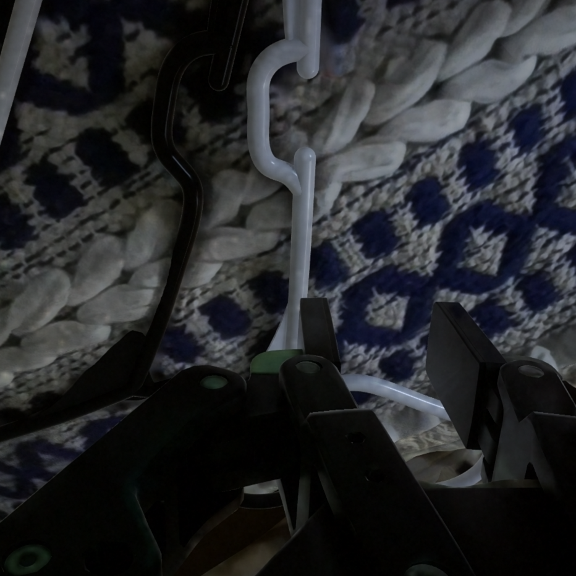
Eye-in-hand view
Operator: Under 9 cm from the camera, the black coat hanger at [225, 18]?
Robot: no
Operator: Distance from camera to the white coat hanger at [301, 34] minus distance to pixel [123, 559]: what is it? Use cm. Leave out the unit.
Robot: 9
Operator: What's the z-distance of pixel [63, 328] from the camera? Use cm. Leave out the unit.
Robot: 23
Operator: Along the viewing direction, how far away is pixel [319, 542]? Use cm. Leave out the unit.
Robot: 8
Operator: Please verify whether the lens is less than 5 cm from pixel [11, 525].
Robot: no
Operator: What's the camera depth reading for pixel [231, 136]? Use cm. Leave out the unit.
Robot: 20
Operator: Can you tell if pixel [22, 469] is more than 40 cm away from the camera?
Robot: no
Operator: Work out how far pixel [376, 274] is from the camera's viewpoint. Use cm. Leave out the unit.
Robot: 24
